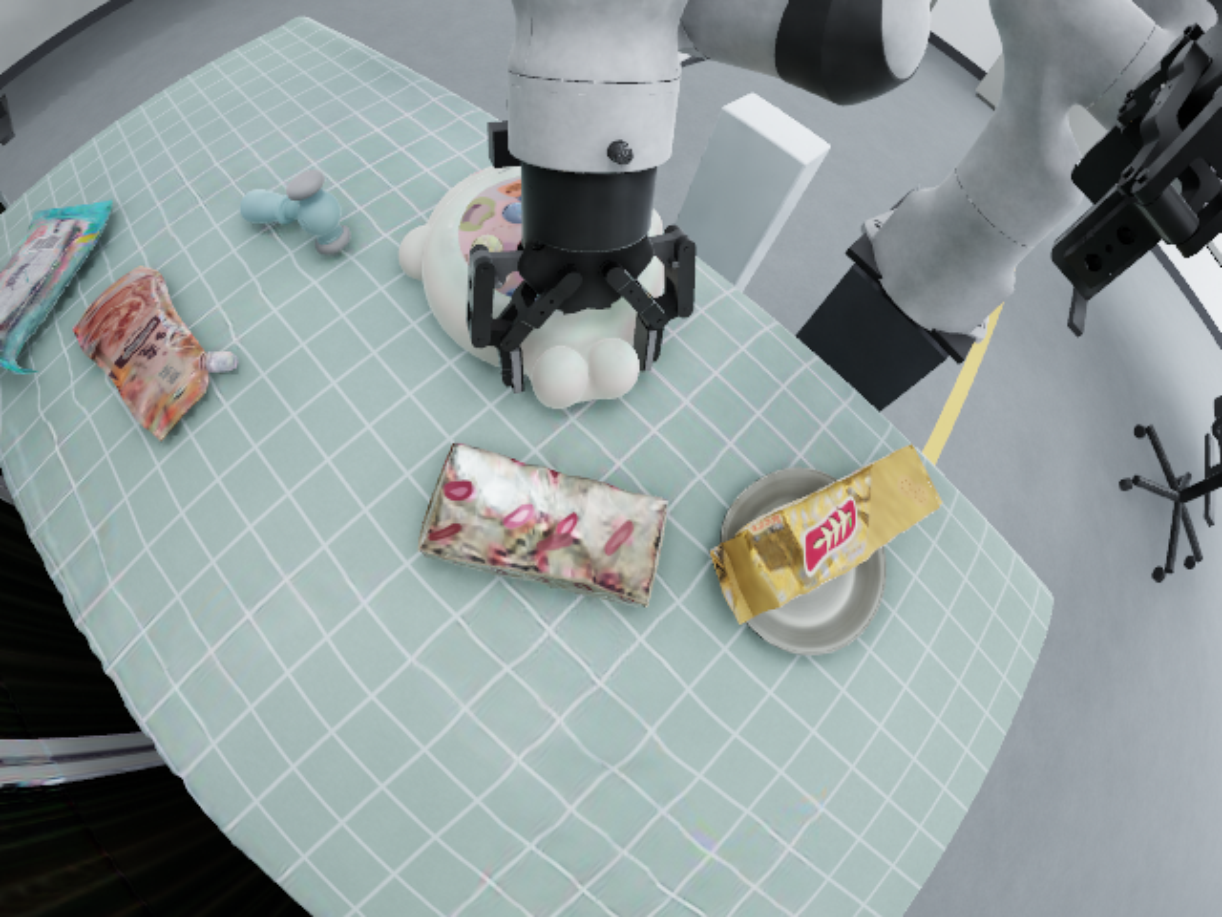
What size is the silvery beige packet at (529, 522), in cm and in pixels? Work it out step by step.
Physical span: about 14.7 cm
Endpoints: (431, 497), (658, 555)
Span in the image = sqrt((658 - 431)^2 + (555 - 497)^2) = 234 px
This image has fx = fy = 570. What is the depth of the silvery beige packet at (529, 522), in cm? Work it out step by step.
Distance = focal length * physical span / span in the image = 570 * 14.7 / 234 = 35.8 cm
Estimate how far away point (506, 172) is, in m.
0.432
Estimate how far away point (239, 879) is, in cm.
41.7
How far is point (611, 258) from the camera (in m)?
0.325
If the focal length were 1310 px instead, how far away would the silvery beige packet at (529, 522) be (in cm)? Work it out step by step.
Distance = focal length * physical span / span in the image = 1310 * 14.7 / 234 = 82.3 cm
